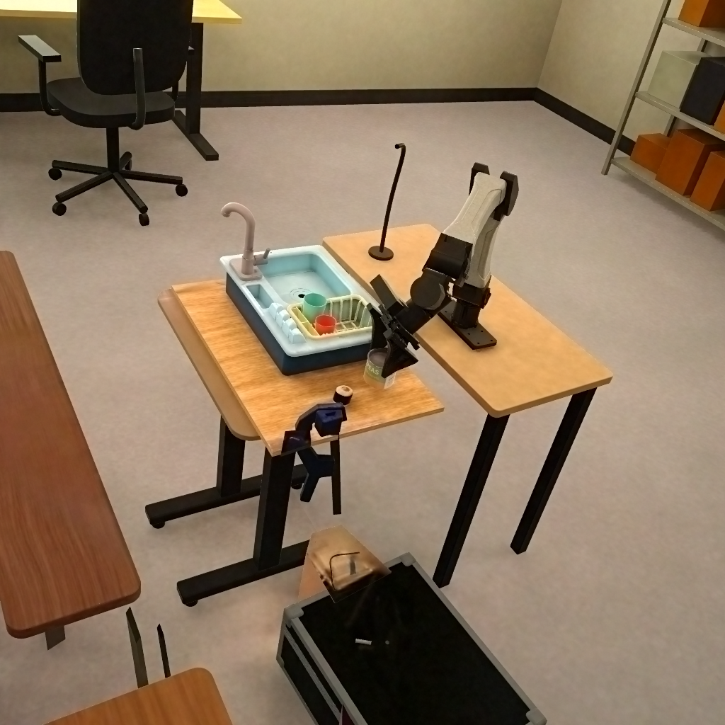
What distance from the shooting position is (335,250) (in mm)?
2122

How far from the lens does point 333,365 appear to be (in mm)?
1637

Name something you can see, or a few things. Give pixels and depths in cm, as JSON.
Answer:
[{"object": "blue clamp", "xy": [316, 466], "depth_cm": 150.3}, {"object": "blue toy sink", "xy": [294, 274], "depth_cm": 187.3}, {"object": "yellow dish rack", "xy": [304, 327], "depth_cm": 158.8}]

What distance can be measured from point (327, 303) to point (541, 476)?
31.68 inches

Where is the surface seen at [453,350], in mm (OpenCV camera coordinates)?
(216, -29, 1824)

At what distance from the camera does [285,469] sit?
69.83 inches

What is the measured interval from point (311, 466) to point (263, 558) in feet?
1.798

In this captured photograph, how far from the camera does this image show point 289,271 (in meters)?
1.868

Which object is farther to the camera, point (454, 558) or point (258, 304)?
point (454, 558)

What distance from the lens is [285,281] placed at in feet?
6.037

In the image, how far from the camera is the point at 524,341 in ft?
6.248

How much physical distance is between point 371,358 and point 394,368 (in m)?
0.060

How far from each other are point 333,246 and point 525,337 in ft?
1.967

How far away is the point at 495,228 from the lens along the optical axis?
1.655 m

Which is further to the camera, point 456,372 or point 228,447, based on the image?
point 228,447

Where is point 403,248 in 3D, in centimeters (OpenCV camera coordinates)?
(11.7, -32.8, 220.0)

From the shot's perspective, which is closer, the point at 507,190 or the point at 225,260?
the point at 507,190

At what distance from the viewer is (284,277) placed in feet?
6.085
